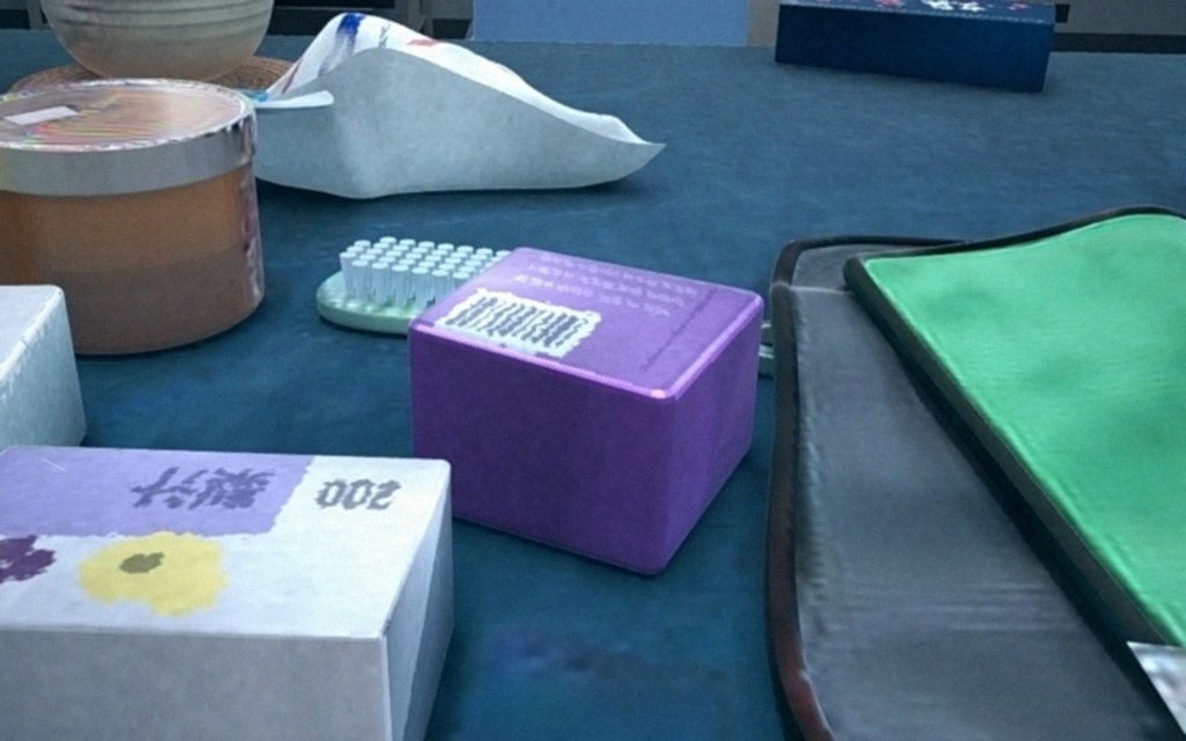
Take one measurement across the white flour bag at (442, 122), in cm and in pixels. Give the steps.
True size ~ 16.4 cm
Endpoints: (267, 89), (648, 161)
Apparent size = sqrt((648 - 267)**2 + (161 - 89)**2) = 388 px
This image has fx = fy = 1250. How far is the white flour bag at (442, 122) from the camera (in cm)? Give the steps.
Distance = focal length * true size / apparent size = 1250 * 16.4 / 388 = 52.8 cm
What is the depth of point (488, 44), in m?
0.804
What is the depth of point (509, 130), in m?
0.508
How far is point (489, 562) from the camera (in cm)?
28.2
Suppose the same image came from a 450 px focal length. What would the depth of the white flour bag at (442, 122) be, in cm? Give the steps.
Distance = focal length * true size / apparent size = 450 * 16.4 / 388 = 19.0 cm
